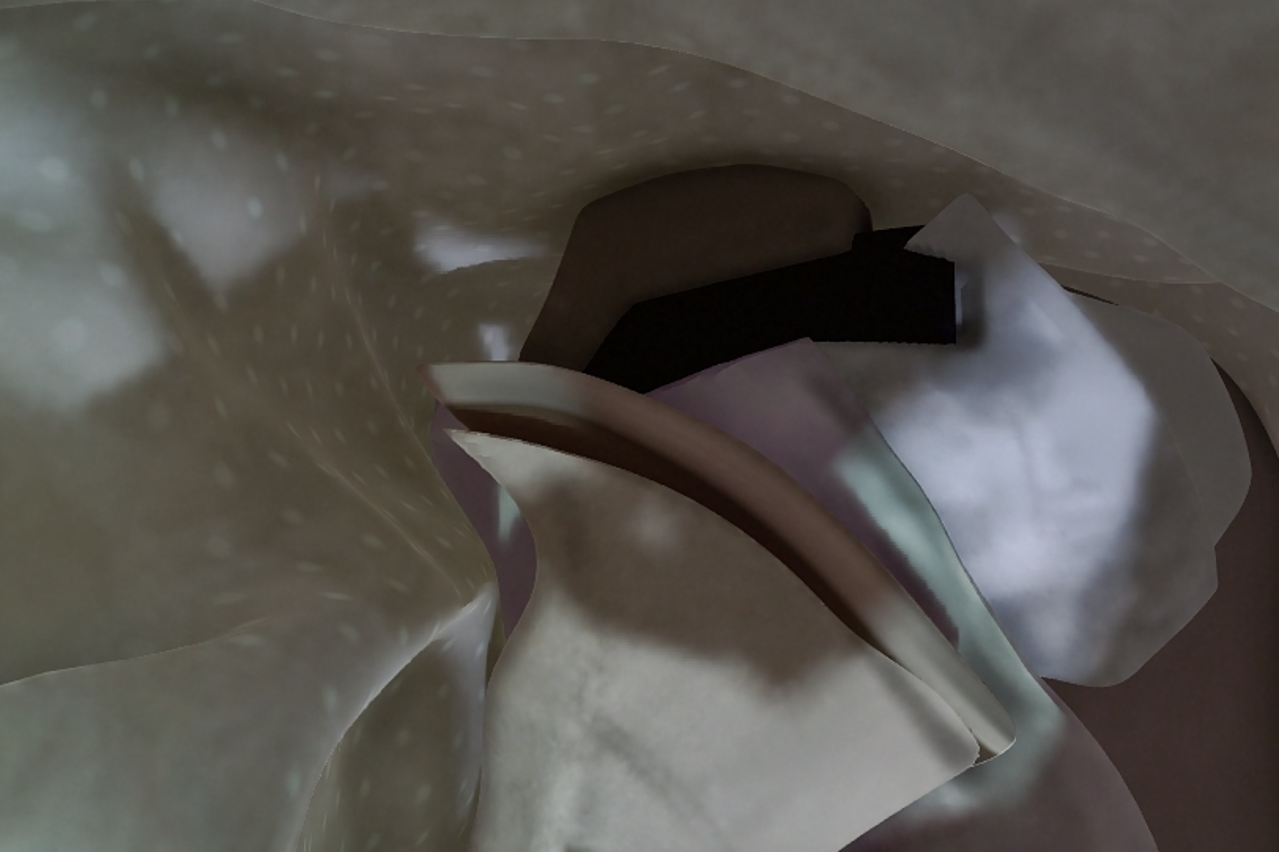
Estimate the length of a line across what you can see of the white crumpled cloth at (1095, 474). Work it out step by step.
Actual span ~ 13.1 cm
Endpoints: (928, 223), (1191, 618)
Span in the image = sqrt((1191 - 928)**2 + (618 - 223)**2) = 475 px
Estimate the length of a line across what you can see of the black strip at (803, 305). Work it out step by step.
Actual span ~ 10.6 cm
Endpoints: (605, 337), (954, 281)
Span in the image = sqrt((954 - 605)**2 + (337 - 281)**2) = 353 px
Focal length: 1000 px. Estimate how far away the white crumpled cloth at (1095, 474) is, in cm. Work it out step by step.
Depth = focal length * actual span / span in the image = 1000 * 13.1 / 475 = 27.6 cm
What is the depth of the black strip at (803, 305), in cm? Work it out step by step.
Depth = focal length * actual span / span in the image = 1000 * 10.6 / 353 = 30.0 cm
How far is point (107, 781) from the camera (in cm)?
8.5
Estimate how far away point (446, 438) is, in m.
0.34
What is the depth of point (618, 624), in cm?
24.4
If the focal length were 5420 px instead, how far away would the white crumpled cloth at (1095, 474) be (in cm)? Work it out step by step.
Depth = focal length * actual span / span in the image = 5420 * 13.1 / 475 = 149.5 cm
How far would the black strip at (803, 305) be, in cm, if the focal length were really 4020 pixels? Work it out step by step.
Depth = focal length * actual span / span in the image = 4020 * 10.6 / 353 = 120.7 cm
